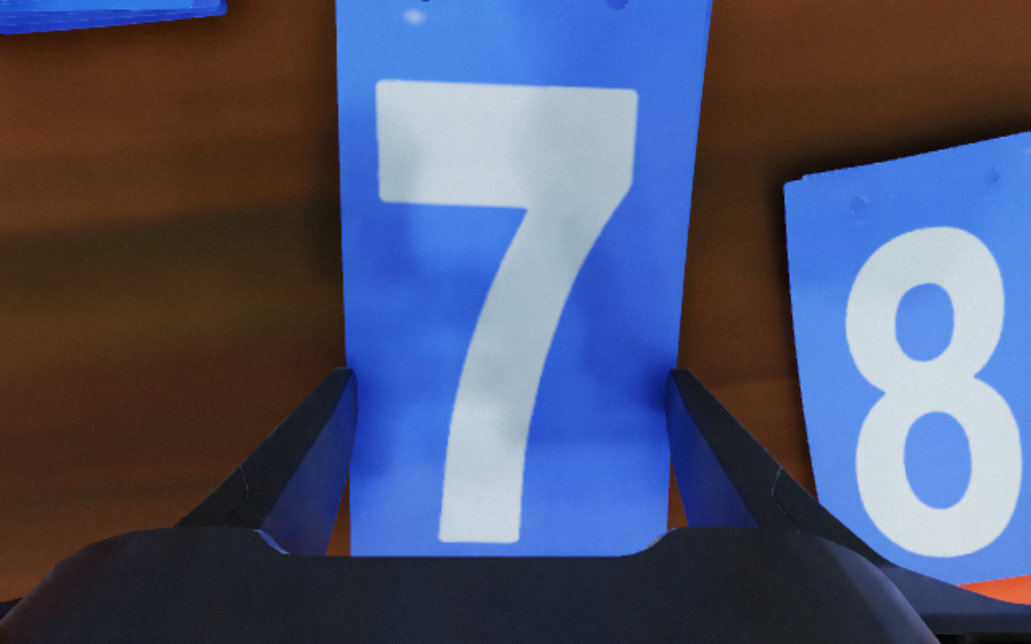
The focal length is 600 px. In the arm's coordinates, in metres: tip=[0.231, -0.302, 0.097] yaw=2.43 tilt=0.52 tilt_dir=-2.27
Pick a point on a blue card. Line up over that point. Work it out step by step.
Blue card: pixel (74, 16)
Spot straight below the gripper: (508, 340)
Offset right in the picture ≈ -0.118 m
Offset up in the picture ≈ 0.092 m
Picture right, in the arm's axes = (cos(yaw), sin(yaw)) = (cos(2.43), sin(2.43)) = (-0.757, 0.653)
Picture up, in the arm's axes = (-sin(yaw), cos(yaw)) = (-0.653, -0.757)
Move = offset right × picture right + offset up × picture up = -0.118 × (-0.757, 0.653) + 0.092 × (-0.653, -0.757) = (0.029, -0.147) m
New position = tip + move = (0.231, -0.302) + (0.029, -0.147) = (0.260, -0.449) m
Distance to move = √(0.029² + (-0.147)²) = 0.150 m
Lined up before moving (within 0.02 m)? 0.150 ≥ 0.02, so no
